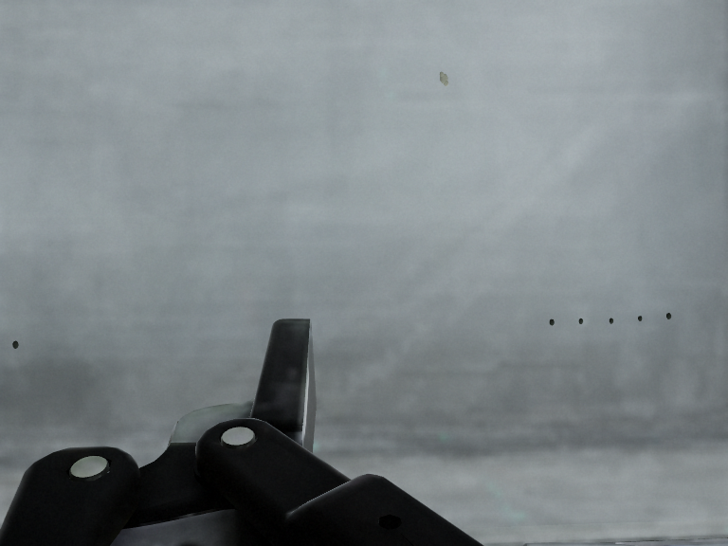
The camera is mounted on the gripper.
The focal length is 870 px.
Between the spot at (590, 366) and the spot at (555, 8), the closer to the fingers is the spot at (590, 366).
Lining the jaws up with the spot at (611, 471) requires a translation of 3in to the right and 5in down.
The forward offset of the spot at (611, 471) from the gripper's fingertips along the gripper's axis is 5in.
